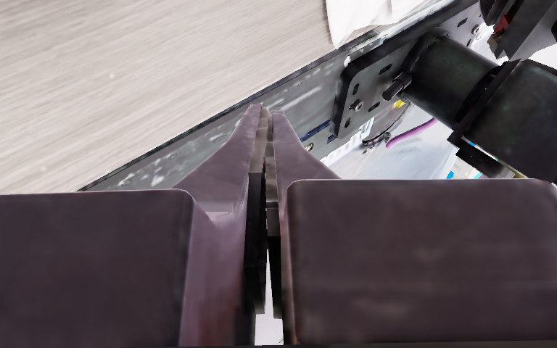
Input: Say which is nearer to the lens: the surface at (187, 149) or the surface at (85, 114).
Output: the surface at (85, 114)
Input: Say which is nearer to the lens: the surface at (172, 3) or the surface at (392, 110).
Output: the surface at (172, 3)
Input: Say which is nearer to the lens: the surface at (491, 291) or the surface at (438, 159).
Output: the surface at (491, 291)
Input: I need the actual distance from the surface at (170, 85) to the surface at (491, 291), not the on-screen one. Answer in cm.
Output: 23.2 centimeters
